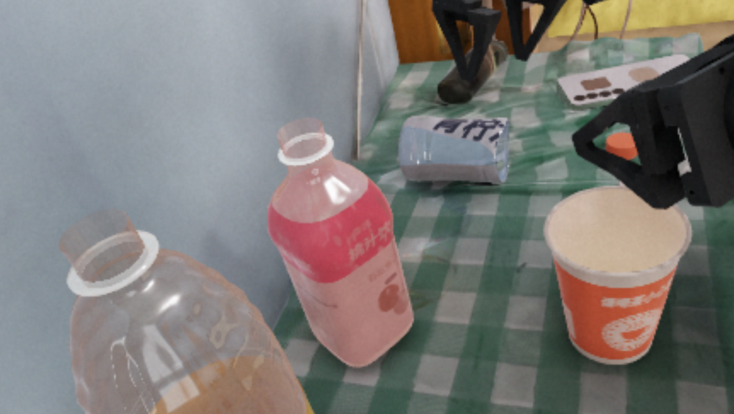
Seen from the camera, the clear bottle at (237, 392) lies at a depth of 22.9 centimetres.
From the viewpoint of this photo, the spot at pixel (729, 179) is 29.3 centimetres away.
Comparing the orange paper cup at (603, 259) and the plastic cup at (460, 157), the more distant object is the plastic cup.
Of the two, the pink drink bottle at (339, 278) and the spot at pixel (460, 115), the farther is the spot at pixel (460, 115).
